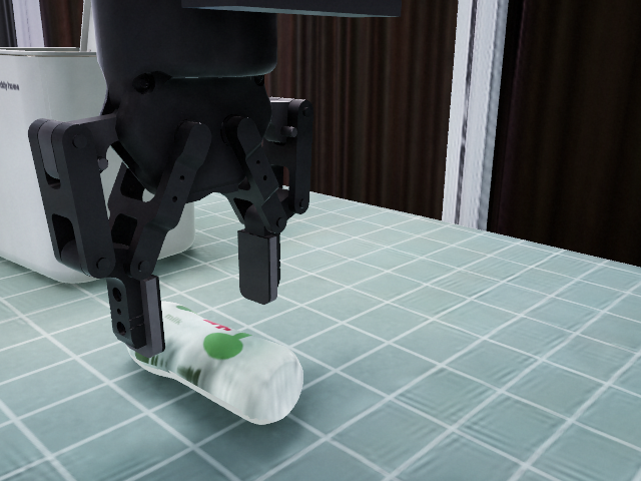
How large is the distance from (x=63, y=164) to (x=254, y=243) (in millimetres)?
116

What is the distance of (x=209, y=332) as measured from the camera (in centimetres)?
30.4

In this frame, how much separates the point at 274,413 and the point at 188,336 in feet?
0.196

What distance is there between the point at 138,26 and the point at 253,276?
0.141m

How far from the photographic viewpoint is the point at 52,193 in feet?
0.760

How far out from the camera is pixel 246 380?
275 millimetres

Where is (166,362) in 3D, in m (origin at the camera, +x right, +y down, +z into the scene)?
(-0.078, 0.061, 0.309)

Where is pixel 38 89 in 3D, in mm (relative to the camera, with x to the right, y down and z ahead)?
(-185, -99, 405)

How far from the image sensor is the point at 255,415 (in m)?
0.278

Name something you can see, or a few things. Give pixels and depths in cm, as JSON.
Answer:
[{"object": "small white bottle", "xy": [206, 366], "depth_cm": 29.1}]

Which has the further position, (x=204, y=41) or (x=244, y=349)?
(x=244, y=349)

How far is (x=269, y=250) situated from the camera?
31.3 centimetres

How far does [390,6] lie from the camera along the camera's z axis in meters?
0.238

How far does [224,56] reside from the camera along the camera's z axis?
233 mm

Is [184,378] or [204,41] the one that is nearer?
[204,41]

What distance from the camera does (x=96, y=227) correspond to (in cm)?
23.2

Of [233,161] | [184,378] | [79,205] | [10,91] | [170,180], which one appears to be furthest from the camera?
[10,91]

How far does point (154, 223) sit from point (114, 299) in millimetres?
39
